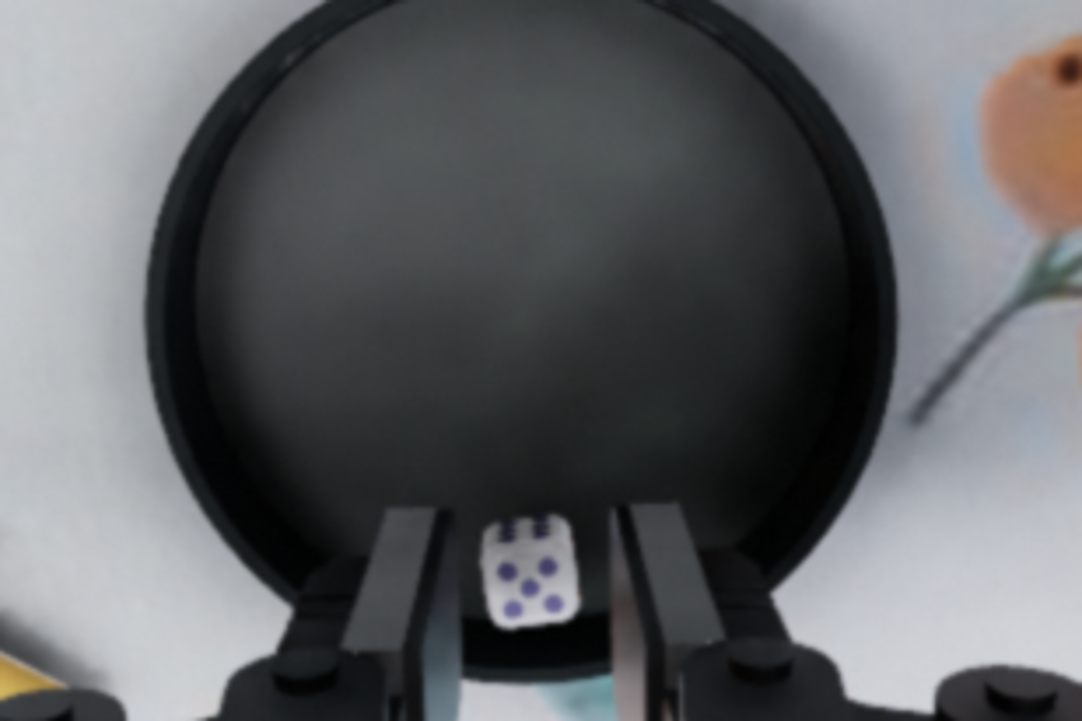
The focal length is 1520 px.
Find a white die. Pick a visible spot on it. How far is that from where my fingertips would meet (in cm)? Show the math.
Where the fingertips would meet: at (535, 620), depth: about 15.4 cm
White die: at (519, 593), depth: about 18.0 cm
Ahead = object depth - fingertip depth = 18.0 - 15.4 = 2.6 cm
Right of the fingertips: about -0.3 cm
Down from the fingertips: about -0.1 cm
Straight-line distance = sqrt(ahead^2 + right^2 + down^2) = sqrt(2.6^2 + (-0.3)^2 + (-0.1)^2) = 2.6 cm
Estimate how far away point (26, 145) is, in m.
0.176
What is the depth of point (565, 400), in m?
0.184
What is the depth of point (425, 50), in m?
0.171
